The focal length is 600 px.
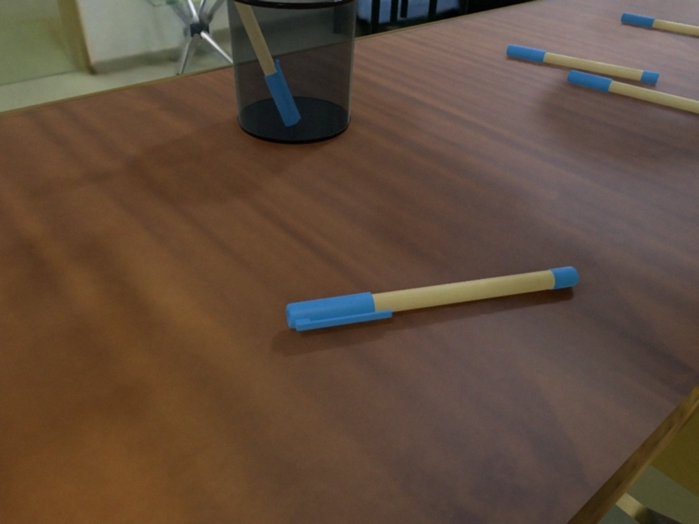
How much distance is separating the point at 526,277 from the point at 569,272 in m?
0.023

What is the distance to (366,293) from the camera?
0.261 meters

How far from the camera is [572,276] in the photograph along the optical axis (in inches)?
11.18

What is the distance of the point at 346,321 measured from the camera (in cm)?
25.4

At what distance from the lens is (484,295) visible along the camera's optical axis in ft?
0.898

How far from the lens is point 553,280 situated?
28.2 cm

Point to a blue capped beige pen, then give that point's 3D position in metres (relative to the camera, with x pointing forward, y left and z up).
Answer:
(469, 288), at (0.271, -0.054, -0.012)

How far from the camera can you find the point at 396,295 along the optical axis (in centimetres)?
26.3

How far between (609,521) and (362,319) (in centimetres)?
12.6

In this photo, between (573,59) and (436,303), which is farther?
(573,59)

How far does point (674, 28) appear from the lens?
69.2cm

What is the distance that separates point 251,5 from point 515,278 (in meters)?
0.226

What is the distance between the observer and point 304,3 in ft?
1.164

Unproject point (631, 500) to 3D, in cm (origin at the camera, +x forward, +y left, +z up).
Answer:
(23.3, -11.0, -9.3)

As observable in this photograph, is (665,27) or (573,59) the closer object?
(573,59)

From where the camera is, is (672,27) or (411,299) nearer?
(411,299)

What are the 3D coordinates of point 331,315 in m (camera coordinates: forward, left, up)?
(0.254, 0.008, -0.023)

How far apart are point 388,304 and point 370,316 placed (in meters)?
0.011
